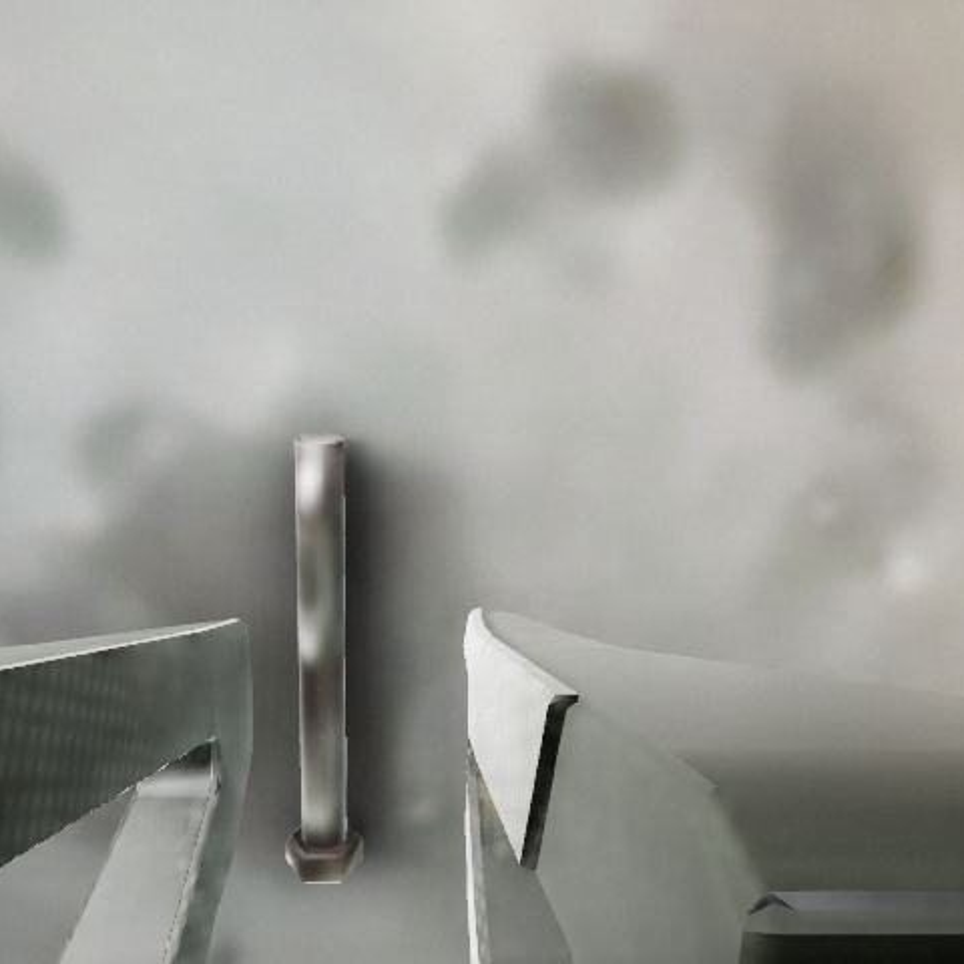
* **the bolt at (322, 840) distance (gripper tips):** 1.1 inches
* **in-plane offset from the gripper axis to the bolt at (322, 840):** 0.2 inches left and 1.0 inches down
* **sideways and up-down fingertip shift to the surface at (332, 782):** 0.2 inches left and 0.7 inches down
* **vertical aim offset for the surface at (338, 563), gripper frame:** 0.3 inches up
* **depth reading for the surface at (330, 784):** 4.3 inches
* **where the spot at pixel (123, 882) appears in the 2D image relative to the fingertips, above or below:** below
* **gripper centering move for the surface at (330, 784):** 0.2 inches left and 0.7 inches down
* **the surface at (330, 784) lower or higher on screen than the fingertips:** lower
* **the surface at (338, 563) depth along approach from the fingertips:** 0.4 inches
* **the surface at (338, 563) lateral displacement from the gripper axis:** 0.1 inches left
